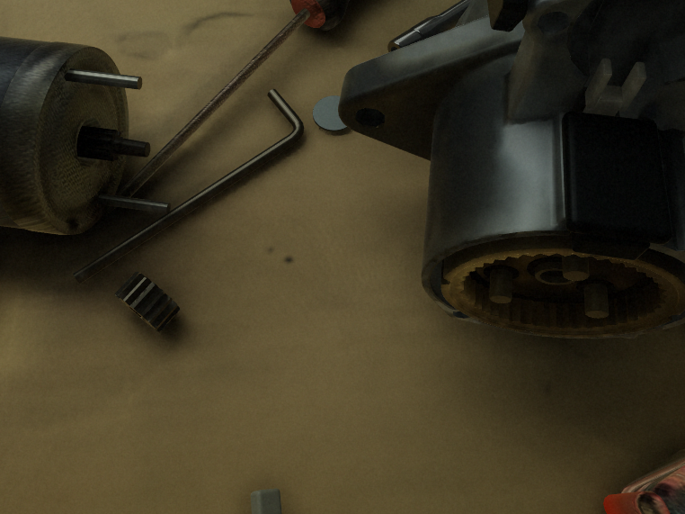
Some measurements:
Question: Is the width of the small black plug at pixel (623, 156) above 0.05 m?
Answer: No

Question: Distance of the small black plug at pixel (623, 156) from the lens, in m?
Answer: About 0.131 m

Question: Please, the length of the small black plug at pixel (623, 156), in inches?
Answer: About 1.3 in

